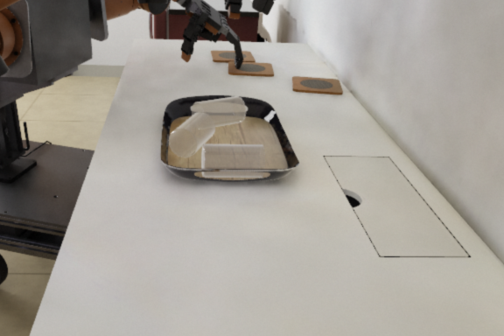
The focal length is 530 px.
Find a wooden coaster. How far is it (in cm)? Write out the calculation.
Location: (243, 69)
Edge pixels: (228, 68), (272, 70)
Size in pixels = √((272 − 228)² + (70 − 68)²) = 44 px
Actual size ≈ 14.8 cm
Depth = focal length × actual size ÷ size in pixels = 530 × 14.8 ÷ 44 = 178.3 cm
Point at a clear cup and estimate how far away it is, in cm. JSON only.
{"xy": [186, 137], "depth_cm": 111.4}
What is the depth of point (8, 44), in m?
1.262
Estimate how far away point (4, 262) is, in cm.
187.3
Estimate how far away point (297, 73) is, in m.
1.783
